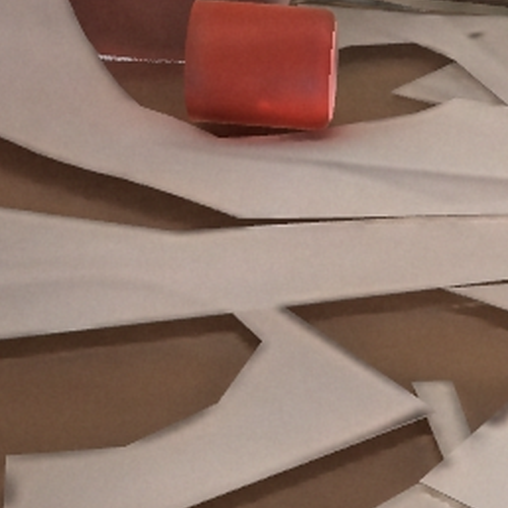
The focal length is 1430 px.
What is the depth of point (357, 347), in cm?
17.1
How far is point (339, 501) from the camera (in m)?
0.14
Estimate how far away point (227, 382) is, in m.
0.16
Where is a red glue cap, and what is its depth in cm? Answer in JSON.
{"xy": [276, 54], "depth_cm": 21.1}
